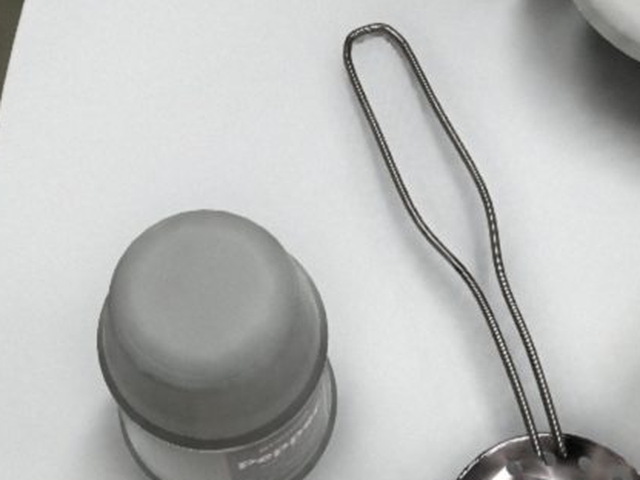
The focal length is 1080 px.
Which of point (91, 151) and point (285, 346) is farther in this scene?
point (91, 151)

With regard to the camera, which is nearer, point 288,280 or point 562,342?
point 288,280

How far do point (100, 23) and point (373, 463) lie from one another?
4.78 inches

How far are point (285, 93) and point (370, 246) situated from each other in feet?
0.139

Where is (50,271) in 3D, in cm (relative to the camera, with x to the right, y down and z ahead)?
(-5.9, 0.7, 23.4)

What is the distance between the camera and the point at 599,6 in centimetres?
22.5

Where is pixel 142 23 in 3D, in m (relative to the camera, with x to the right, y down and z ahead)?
(-0.042, -0.051, 0.257)

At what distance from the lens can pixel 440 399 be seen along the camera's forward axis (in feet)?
0.741

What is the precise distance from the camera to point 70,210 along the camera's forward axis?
23.9 centimetres

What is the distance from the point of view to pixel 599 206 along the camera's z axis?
243mm

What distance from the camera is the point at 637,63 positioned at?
0.256 meters

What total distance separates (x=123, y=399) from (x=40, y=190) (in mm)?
84

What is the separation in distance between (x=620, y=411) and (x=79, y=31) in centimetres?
14.9

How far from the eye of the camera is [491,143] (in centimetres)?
24.8

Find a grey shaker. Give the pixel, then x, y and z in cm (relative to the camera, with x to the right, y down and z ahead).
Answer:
[217, 403], at (-1.5, 2.4, 15.9)

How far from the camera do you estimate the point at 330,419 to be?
8.64 inches

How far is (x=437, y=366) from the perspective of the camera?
9.00 inches
